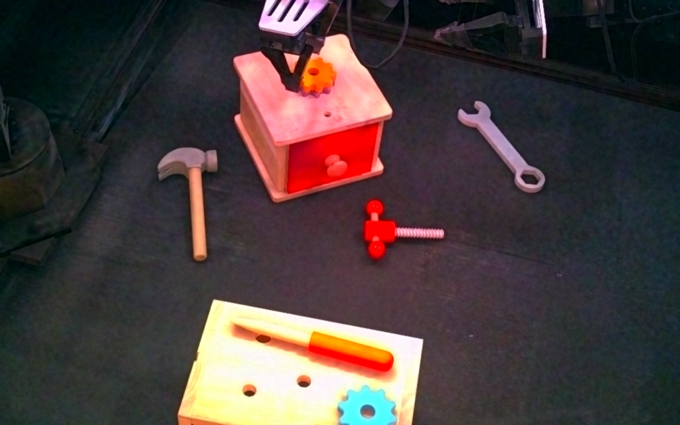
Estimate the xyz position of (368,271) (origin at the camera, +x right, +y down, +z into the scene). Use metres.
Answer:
(0.034, 0.069, 1.134)

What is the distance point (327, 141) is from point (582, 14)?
325 millimetres

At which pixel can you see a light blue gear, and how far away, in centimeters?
[356,399], 87.4 centimeters

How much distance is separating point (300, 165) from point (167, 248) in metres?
0.183

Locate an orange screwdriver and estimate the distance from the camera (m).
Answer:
[361,354], 0.893 m

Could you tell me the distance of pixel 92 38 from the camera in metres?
1.347

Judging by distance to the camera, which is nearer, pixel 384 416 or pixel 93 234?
pixel 384 416

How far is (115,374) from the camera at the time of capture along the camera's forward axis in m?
1.023

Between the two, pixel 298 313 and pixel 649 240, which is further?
pixel 649 240

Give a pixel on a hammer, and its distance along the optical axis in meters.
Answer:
(190, 159), 1.184 meters

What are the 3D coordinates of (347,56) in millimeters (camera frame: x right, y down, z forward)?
(9, -192, 1201)

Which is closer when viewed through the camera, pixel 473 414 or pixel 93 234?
pixel 473 414

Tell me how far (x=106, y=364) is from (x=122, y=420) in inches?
2.67

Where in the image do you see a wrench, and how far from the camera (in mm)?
(509,159), 1252 mm

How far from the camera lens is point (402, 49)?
54.50 inches

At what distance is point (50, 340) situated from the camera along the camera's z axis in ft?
3.420

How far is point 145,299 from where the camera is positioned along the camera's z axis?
1085 millimetres

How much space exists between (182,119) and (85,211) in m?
0.189

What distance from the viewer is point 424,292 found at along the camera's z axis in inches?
44.16

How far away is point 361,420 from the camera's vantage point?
2.825 ft

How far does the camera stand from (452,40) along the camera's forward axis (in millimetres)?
1133
